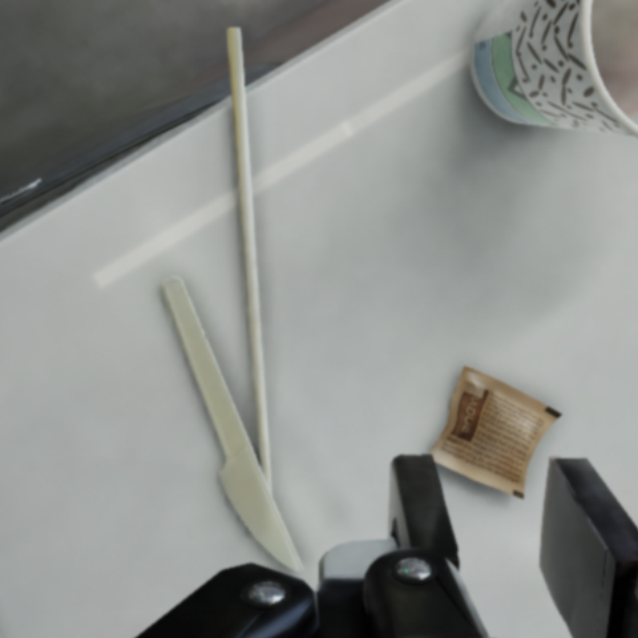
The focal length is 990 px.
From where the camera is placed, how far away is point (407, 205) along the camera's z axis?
450 mm

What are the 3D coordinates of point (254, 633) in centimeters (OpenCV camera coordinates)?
(-0.7, 3.5, 11.0)

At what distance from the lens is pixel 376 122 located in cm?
43.9

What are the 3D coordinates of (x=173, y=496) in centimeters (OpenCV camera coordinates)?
(-6.4, 7.8, 43.4)

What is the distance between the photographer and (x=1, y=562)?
1.359 ft

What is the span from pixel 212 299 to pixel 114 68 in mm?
886

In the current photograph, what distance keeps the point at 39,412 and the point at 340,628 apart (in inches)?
12.31

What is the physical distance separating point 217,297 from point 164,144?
68 millimetres

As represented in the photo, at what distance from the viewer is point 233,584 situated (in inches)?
4.69

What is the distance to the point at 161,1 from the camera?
48.81 inches

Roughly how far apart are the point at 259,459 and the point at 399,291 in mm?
99

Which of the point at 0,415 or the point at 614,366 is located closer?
the point at 0,415

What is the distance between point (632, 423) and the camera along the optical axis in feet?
1.666

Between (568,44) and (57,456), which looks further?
(57,456)

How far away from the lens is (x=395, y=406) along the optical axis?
462 mm

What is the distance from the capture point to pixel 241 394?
1.434 ft

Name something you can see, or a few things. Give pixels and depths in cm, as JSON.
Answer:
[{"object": "brown small packet", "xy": [473, 431], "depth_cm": 47.2}, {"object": "long white stick", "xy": [235, 68], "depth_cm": 41.0}, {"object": "utensil", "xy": [266, 520], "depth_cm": 44.3}]

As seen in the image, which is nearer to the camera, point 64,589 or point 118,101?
point 64,589
